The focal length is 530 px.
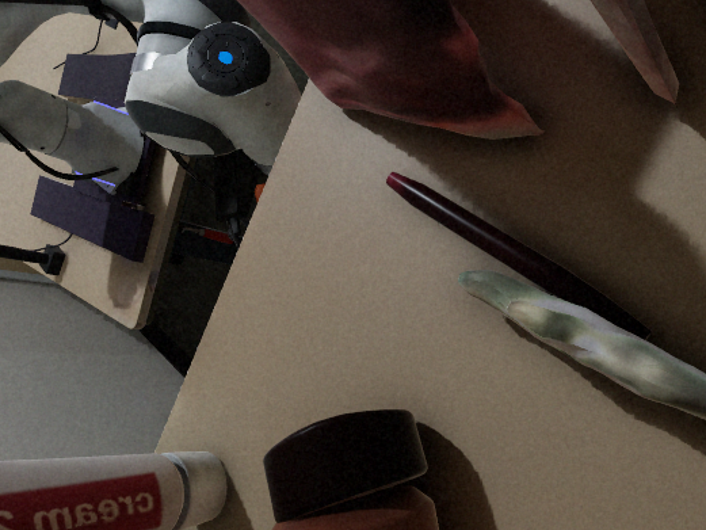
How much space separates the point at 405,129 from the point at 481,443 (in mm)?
113

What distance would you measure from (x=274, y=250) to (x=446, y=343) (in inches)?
3.59

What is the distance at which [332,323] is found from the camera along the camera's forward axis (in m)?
0.203

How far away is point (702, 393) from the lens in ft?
0.333

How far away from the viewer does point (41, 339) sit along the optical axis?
1963 mm

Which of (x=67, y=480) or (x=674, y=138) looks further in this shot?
(x=67, y=480)

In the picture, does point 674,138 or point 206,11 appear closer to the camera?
point 674,138

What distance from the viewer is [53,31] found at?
1.605 meters

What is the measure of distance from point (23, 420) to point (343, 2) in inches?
67.68

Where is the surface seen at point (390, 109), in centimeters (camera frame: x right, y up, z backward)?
(1.4, 4.9, -17.7)

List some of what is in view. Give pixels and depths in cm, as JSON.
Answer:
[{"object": "dark maroon pen", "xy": [526, 262], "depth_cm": 15.3}]

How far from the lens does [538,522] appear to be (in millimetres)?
143

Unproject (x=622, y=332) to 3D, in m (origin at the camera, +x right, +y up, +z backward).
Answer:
(0.066, -0.017, -0.123)

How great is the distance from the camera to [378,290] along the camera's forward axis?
192 millimetres

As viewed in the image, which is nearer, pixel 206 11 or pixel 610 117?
pixel 610 117

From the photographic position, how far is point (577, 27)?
162 mm

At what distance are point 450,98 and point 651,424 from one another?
10.5 centimetres

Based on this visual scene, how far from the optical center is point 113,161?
44.43 inches
